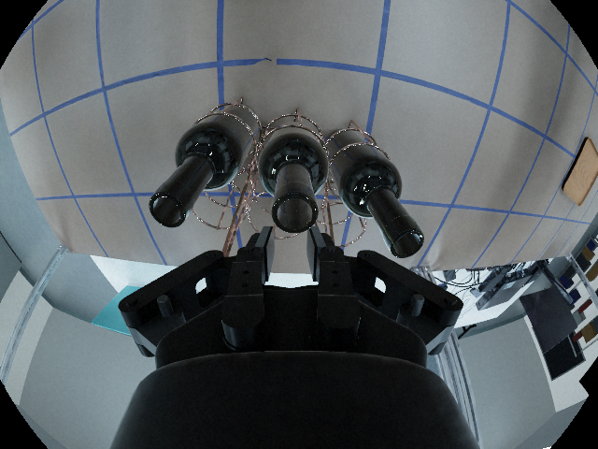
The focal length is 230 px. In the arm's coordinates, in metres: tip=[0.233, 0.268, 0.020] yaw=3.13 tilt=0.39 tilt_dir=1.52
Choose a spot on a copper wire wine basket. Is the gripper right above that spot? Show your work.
Copper wire wine basket: at (256, 154)
Going straight down, the gripper lands at: (291, 201)
Gap right in the picture ≈ -0.042 m
Gap up in the picture ≈ 0.001 m
Picture right, in the arm's axes = (cos(yaw), sin(yaw)) = (cos(3.13), sin(3.13)) = (-1.000, 0.012)
Picture up, in the arm's axes = (-sin(yaw), cos(yaw)) = (-0.012, -1.000)
Move = gap right × picture right + gap up × picture up = -0.042 × (-1.000, 0.012) + 0.001 × (-0.012, -1.000) = (0.042, -0.002) m
Goal = tip + move = (0.233, 0.268) + (0.042, -0.002) = (0.275, 0.266) m
Distance to move = √(0.042² + (-0.002)²) = 0.042 m
Lined up (within 0.02 m)? 0.042 ≥ 0.02, so no
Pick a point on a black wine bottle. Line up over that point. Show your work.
Black wine bottle: at (300, 181)
Going straight down, the gripper lands at: (291, 201)
Gap right in the picture ≈ 0.007 m
Gap up in the picture ≈ 0.032 m
Picture right, in the arm's axes = (cos(yaw), sin(yaw)) = (cos(3.13), sin(3.13)) = (-1.000, 0.012)
Picture up, in the arm's axes = (-sin(yaw), cos(yaw)) = (-0.012, -1.000)
Move = gap right × picture right + gap up × picture up = 0.007 × (-1.000, 0.012) + 0.032 × (-0.012, -1.000) = (-0.007, -0.032) m
Goal = tip + move = (0.233, 0.268) + (-0.007, -0.032) = (0.226, 0.236) m
Distance to move = √((-0.007)² + (-0.032)²) = 0.033 m
Lined up to begin with (within 0.02 m)? 0.033 ≥ 0.02, so no
